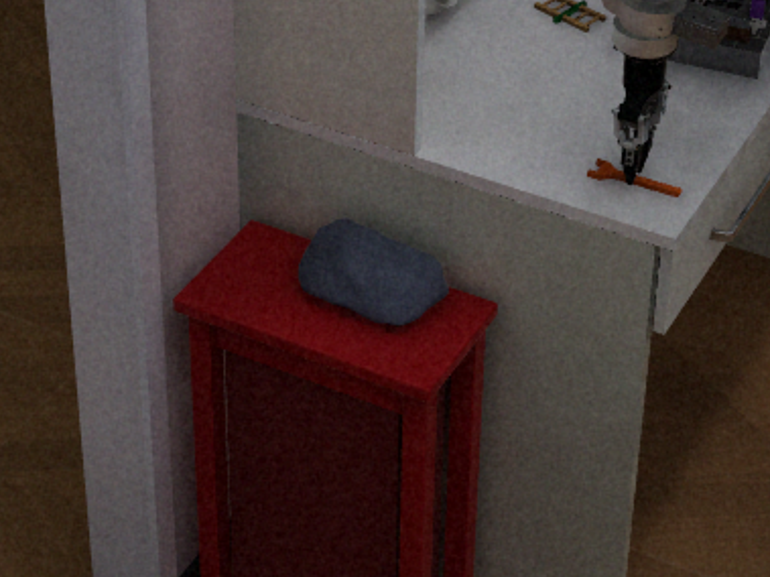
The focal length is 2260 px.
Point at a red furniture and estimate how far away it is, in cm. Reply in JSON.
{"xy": [293, 425], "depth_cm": 283.9}
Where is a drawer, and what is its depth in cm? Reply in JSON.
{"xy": [689, 252], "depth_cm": 269.4}
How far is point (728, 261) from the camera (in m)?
3.806
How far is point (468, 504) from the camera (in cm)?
294.2
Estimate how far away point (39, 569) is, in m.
3.189
